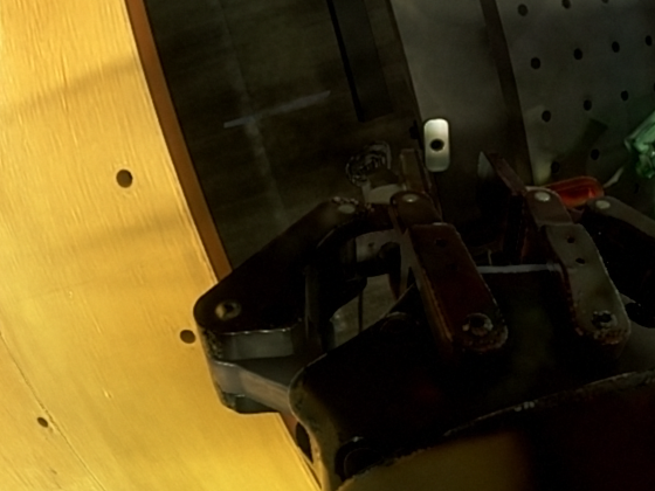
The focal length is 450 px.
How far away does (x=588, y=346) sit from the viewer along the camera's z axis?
7.0 cm

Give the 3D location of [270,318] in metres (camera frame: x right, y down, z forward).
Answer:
(-0.011, 0.014, 0.083)

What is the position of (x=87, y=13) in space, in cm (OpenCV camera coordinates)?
(-10.7, -9.6, 15.8)

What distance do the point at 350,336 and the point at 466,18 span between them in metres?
1.08

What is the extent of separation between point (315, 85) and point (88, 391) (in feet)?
2.92

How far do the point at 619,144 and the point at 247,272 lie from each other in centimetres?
20.2

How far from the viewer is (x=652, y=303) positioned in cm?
9.8

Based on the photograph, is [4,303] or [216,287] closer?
[216,287]

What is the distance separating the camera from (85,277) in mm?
198

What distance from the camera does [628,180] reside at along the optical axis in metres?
0.20

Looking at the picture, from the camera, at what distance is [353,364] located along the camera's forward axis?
7.8 cm

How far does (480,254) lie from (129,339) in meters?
0.17

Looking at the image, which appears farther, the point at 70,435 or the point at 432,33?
the point at 70,435

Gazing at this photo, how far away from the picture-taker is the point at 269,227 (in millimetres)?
1089

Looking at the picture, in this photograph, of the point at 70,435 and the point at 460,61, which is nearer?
the point at 460,61

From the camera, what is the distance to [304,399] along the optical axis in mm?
71

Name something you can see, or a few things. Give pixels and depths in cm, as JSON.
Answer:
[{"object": "steel slide nut", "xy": [431, 130], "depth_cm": 19.5}]

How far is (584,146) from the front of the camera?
193mm
